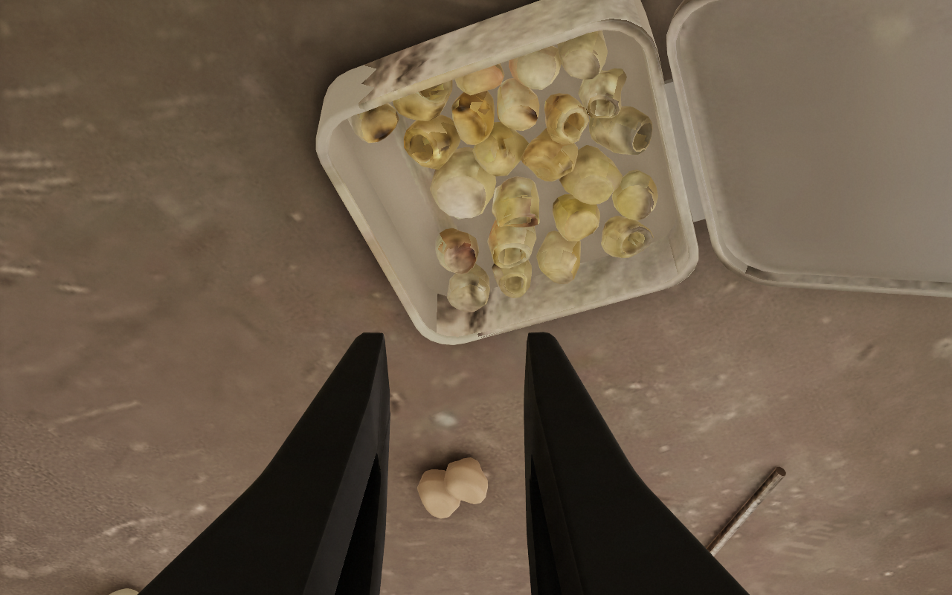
The separation between the fingertips and the thin rod measures 16.8 cm.
The lateral shift required before the jaws line up with the spot at (677, 79) is 3.5 cm to the right.
The separation between the fingertips and the spot at (889, 18) measures 7.9 cm.
Distance from the fingertips to the spot at (297, 21): 7.4 cm.
In camera coordinates, the spot at (677, 79) has a depth of 15.3 cm.
